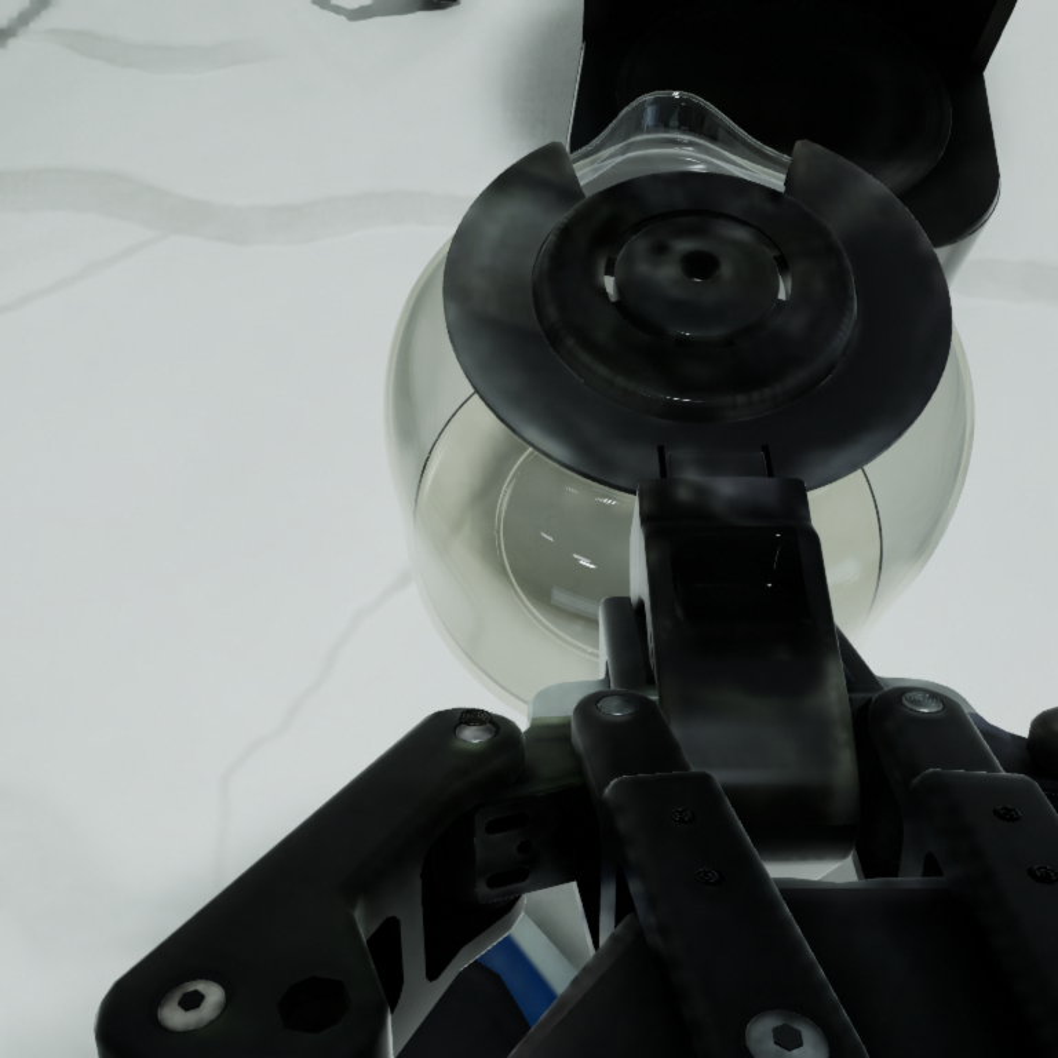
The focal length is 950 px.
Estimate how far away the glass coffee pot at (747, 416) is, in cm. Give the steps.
Physical size ~ 10.9 cm
Opposite edges: (384, 380), (936, 547)
Apparent size = sqrt((936 - 384)**2 + (547 - 380)**2) = 577 px
Distance = focal length * physical size / apparent size = 950 * 10.9 / 577 = 17.9 cm
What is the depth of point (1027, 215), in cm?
36.0
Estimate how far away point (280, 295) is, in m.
0.35
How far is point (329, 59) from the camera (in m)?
0.41
